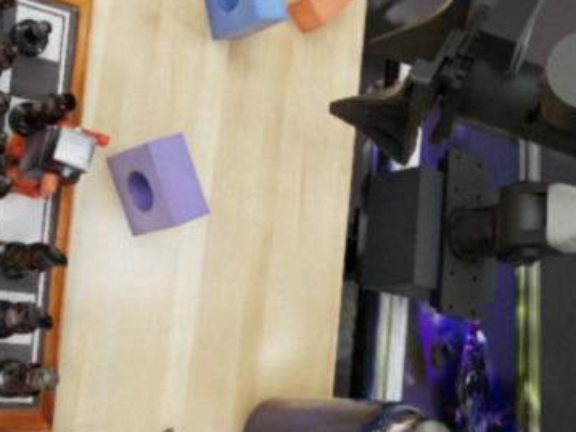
Q: Which one's further back, pixel x=452, y=268 or the purple block seen at x=164, y=164?
A: pixel x=452, y=268
Q: What is the Euclidean distance between pixel x=2, y=148 and the blue block seen at x=250, y=2?
A: roughly 32.6 centimeters
Q: Work out how far pixel x=160, y=48 is from the camera's viewpoint.
A: roughly 87.7 centimeters
Q: closest to cam between the blue block seen at x=250, y=2 and pixel x=359, y=103?
A: pixel x=359, y=103
Q: Depth-wise, which is further back, pixel x=37, y=283 or pixel x=2, y=148?
A: pixel x=37, y=283
Q: For the log: distance between pixel x=37, y=283 and the purple block seen at x=164, y=164?
A: roughly 14.1 centimeters
